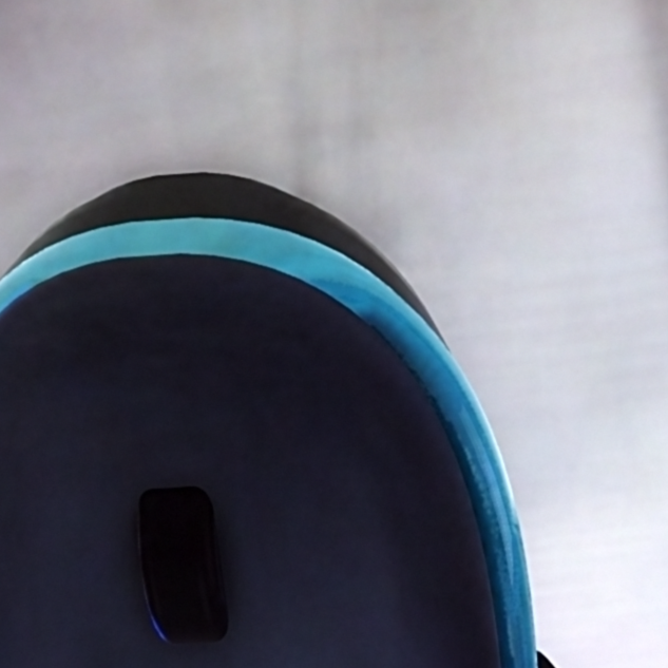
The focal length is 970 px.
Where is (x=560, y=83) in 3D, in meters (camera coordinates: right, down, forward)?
(0.030, -0.033, 0.125)

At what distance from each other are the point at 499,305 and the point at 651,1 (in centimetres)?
4.6

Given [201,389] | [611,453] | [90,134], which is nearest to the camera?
[201,389]

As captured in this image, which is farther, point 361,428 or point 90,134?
point 90,134

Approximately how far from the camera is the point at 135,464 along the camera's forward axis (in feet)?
0.246

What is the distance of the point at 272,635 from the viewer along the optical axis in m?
0.079

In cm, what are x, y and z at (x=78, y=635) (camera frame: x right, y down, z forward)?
(-2.1, 2.4, 8.0)

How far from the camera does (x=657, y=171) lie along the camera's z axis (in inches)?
5.15

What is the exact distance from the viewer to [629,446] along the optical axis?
0.152m

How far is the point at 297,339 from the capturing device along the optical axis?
73mm

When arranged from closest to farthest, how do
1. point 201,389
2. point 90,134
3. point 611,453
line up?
1. point 201,389
2. point 90,134
3. point 611,453

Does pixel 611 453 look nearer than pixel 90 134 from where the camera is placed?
No

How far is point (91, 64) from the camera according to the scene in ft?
0.409

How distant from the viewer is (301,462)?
7.5 cm

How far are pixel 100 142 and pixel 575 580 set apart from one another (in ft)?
0.345

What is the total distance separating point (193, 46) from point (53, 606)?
7.3cm

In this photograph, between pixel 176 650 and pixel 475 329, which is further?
pixel 475 329

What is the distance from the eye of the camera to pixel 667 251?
0.448 feet

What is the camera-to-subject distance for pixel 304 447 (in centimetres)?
7.5

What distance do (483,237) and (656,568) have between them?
0.069m

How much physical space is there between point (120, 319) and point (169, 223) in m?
0.010

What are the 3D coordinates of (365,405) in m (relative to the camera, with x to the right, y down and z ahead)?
(0.002, 0.006, 0.075)

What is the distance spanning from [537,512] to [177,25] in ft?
0.308
